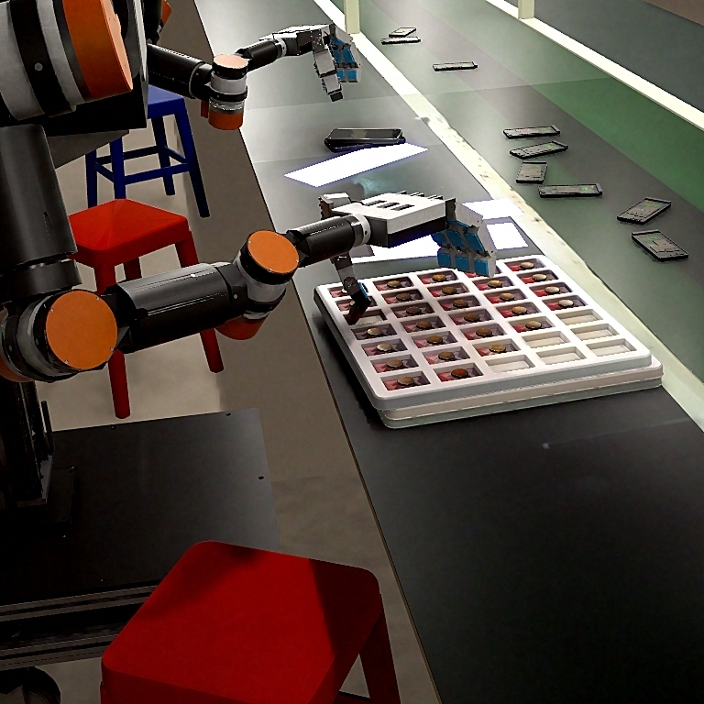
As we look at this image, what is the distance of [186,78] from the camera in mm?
2271

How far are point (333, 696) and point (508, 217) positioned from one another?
94.4 cm

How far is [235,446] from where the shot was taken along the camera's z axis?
216.7 centimetres

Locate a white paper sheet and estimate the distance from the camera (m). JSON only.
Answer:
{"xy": [307, 175], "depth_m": 2.350}

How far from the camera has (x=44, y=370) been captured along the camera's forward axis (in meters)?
1.26

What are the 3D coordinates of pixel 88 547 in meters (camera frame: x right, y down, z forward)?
(-0.428, 0.318, 1.905)

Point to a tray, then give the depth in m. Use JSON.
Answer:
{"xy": [525, 402], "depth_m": 1.462}

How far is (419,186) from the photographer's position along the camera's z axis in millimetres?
2260

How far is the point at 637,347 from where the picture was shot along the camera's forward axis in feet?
4.92

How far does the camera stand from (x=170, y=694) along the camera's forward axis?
1.48 meters

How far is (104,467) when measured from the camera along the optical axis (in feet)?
6.97

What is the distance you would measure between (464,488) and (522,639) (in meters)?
0.26

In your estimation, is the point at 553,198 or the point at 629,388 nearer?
the point at 629,388

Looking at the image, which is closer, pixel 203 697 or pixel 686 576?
pixel 686 576

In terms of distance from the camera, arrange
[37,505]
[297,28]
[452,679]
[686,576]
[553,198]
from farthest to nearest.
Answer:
[297,28], [553,198], [37,505], [686,576], [452,679]

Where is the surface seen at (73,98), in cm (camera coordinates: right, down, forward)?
(-29.8, -27.1, 125.4)

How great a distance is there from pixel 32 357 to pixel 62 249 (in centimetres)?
12.0

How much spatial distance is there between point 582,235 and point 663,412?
0.62m

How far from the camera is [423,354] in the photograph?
152.0cm
